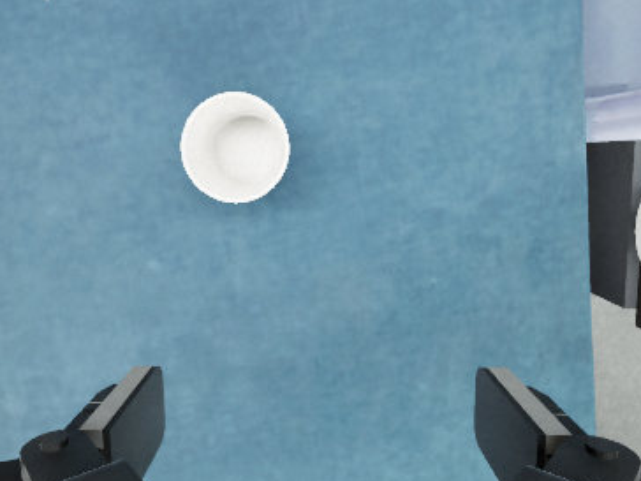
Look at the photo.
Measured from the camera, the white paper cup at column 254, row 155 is 417 mm away.
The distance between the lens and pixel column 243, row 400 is 458 mm.
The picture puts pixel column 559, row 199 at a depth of 435 mm.
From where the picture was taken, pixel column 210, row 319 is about 445 mm away.
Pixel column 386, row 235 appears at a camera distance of 436 mm.
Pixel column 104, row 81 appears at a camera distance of 410 mm.
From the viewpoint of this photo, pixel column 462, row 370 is 457 mm away.
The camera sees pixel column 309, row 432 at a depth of 464 mm.
